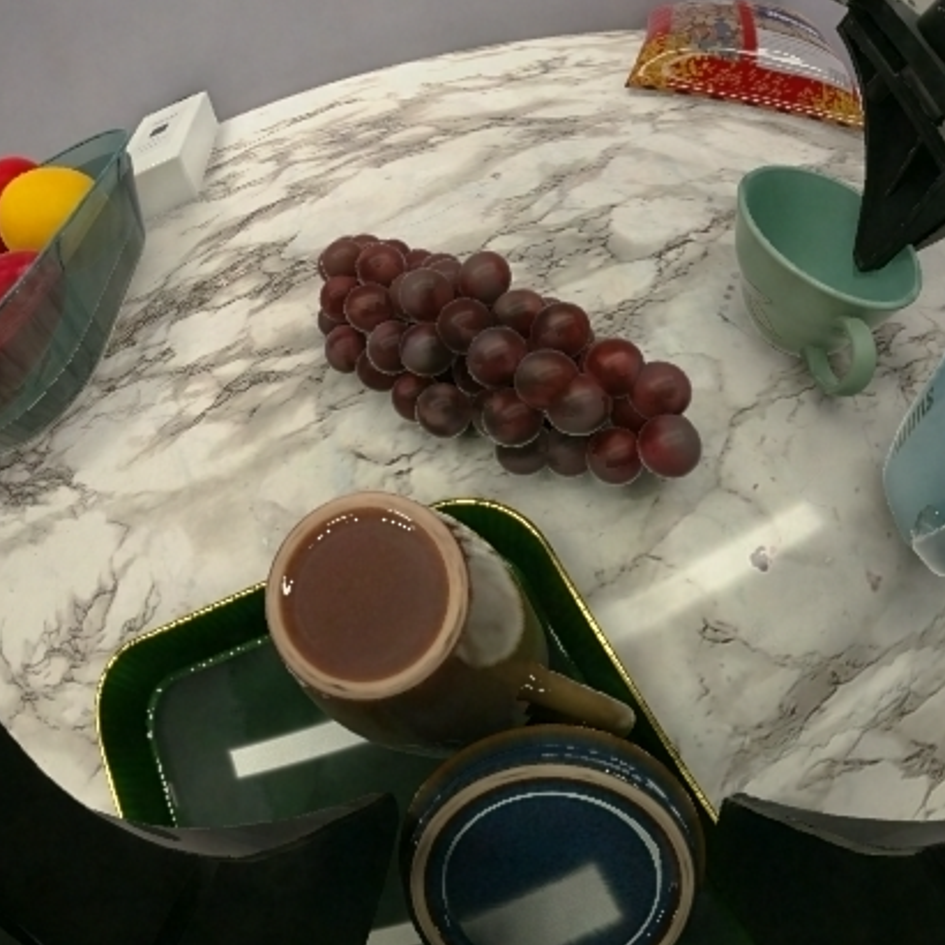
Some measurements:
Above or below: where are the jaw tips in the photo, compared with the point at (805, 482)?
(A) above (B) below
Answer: B
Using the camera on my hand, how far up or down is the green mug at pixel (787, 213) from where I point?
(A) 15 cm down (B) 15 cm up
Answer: B
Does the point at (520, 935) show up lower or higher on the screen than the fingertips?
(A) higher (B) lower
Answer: B
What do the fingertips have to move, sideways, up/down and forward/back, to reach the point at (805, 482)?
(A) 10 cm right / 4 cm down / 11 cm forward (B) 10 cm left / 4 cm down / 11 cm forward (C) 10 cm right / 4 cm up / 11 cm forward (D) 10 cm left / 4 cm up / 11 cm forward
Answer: C
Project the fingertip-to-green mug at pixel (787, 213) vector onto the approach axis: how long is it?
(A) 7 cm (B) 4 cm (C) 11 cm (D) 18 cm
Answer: D
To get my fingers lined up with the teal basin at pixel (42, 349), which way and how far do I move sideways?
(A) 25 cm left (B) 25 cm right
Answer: A
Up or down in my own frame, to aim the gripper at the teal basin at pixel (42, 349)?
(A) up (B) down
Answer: A
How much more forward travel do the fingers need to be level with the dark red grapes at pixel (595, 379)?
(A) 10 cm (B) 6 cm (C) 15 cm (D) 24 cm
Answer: A
